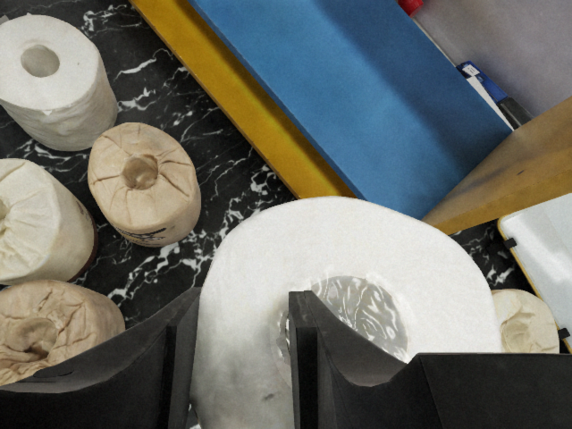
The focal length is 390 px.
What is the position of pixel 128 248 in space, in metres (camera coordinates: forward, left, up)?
(0.470, 0.188, -0.041)

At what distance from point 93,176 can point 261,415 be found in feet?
1.046

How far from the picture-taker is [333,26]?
434 millimetres

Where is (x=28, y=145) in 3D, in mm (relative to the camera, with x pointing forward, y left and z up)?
(476, 311, 83)

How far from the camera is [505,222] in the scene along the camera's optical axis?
0.548 meters

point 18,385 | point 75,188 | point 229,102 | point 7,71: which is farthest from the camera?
point 229,102

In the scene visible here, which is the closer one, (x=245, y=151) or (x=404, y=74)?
(x=404, y=74)

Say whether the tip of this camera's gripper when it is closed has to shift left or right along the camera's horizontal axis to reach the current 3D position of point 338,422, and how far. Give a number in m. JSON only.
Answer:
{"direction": "right", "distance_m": 0.023}

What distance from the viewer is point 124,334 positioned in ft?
0.309

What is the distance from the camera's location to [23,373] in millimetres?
314

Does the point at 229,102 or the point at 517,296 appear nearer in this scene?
the point at 517,296

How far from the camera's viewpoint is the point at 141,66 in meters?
0.531

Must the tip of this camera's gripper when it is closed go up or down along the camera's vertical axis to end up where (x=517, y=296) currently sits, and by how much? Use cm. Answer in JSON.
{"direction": "down", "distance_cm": 6.4}

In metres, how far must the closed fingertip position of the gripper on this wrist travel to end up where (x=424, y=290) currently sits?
0.063

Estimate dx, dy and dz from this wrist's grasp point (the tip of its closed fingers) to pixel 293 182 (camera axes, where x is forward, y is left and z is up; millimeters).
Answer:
(380, -23, 66)

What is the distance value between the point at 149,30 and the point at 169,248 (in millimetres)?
307

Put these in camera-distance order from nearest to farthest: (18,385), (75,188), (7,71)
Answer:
1. (18,385)
2. (7,71)
3. (75,188)

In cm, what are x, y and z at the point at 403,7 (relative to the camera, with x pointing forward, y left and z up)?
(64.7, -19.2, 33.9)

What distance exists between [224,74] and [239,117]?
66 millimetres

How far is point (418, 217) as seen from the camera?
15.62 inches

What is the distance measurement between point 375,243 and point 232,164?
1.307 feet

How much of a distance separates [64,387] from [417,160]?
0.402 m

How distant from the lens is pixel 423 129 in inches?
16.73

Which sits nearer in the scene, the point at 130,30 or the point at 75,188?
the point at 75,188

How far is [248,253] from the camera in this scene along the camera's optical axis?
0.463ft

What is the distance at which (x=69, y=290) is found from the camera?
0.342m

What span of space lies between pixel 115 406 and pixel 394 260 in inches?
4.06
